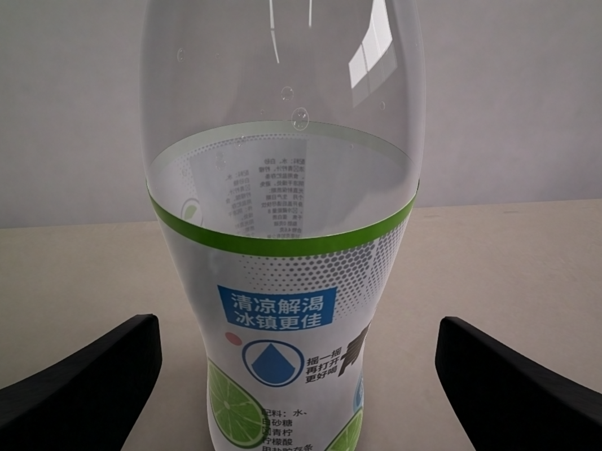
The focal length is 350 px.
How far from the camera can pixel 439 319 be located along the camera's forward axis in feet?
0.741

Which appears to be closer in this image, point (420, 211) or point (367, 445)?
point (367, 445)

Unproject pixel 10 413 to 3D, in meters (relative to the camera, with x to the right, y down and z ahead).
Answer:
(-0.053, 0.035, 0.064)

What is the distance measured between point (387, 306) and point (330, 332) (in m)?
0.158

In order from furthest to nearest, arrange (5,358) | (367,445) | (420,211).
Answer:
(420,211), (5,358), (367,445)

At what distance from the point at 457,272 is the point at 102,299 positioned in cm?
25.2

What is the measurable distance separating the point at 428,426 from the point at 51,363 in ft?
0.663

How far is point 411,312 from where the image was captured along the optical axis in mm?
230

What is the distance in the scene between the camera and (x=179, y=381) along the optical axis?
18.7 cm

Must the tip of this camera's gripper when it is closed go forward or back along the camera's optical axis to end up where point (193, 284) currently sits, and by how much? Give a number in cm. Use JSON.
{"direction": "back", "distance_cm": 3.9}

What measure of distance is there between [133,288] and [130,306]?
0.016 m

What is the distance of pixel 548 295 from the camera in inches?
9.68

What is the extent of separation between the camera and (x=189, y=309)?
0.228 meters

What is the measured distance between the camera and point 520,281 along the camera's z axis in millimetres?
257

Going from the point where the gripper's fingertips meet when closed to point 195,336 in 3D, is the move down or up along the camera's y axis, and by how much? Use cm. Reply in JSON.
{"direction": "down", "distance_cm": 2.7}

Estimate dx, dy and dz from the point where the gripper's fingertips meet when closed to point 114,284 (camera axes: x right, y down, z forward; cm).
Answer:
(-13.0, 0.2, 12.3)

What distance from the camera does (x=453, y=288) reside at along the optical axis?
0.249 m

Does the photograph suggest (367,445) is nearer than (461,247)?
Yes

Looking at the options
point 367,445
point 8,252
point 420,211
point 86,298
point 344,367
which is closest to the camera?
point 344,367

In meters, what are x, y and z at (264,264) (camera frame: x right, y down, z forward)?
(-0.007, 0.008, 0.068)

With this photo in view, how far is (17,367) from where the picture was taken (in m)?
0.191

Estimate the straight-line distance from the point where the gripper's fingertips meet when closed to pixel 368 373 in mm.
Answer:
91

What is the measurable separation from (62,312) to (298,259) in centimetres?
22.3

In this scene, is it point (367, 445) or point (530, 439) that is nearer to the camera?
point (530, 439)

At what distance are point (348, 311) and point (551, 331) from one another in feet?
0.668

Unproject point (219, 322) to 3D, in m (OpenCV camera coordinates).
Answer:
(-0.020, 0.024, 0.086)

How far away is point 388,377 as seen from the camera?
19.1 centimetres
